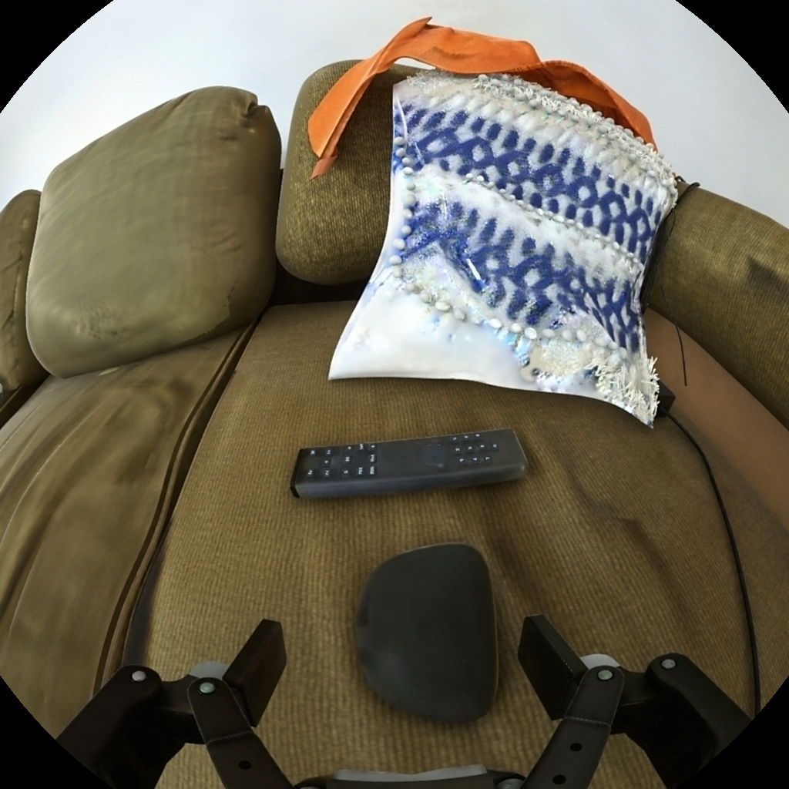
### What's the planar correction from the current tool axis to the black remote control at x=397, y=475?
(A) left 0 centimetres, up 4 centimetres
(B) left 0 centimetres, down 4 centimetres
A

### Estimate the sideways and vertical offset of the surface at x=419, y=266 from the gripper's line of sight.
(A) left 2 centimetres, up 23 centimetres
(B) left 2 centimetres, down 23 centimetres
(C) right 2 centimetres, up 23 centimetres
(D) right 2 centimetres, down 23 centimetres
C

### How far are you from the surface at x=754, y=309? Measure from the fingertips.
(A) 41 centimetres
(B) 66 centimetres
A

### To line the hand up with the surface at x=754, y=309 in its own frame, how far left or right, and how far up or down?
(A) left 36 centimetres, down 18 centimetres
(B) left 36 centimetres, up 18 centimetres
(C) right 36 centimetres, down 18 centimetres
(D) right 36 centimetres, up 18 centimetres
D

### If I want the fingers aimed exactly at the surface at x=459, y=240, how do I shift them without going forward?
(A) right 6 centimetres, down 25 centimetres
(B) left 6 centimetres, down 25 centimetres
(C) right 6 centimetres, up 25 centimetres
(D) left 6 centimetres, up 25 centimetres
C

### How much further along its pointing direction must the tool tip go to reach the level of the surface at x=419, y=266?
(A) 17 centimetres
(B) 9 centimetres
A

